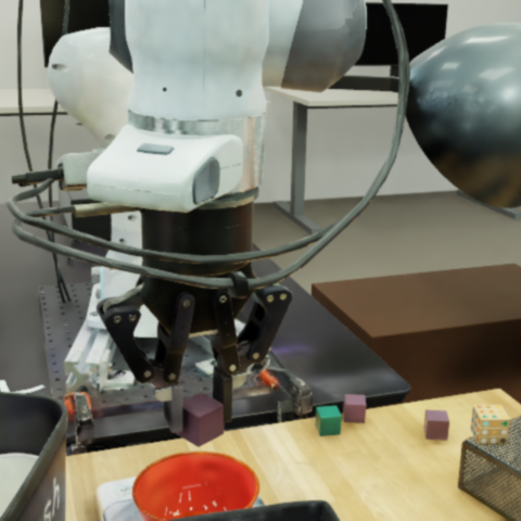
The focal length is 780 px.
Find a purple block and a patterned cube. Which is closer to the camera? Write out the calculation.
Purple block: at (200, 433), depth ≈ 55.3 cm
Patterned cube: at (483, 420), depth ≈ 78.0 cm
Comparison: 55.3 < 78.0
Answer: purple block
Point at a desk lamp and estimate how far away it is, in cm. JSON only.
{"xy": [502, 99], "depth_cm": 56.0}
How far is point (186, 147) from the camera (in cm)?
45.0
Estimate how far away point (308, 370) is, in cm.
107.6
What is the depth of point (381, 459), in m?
0.869
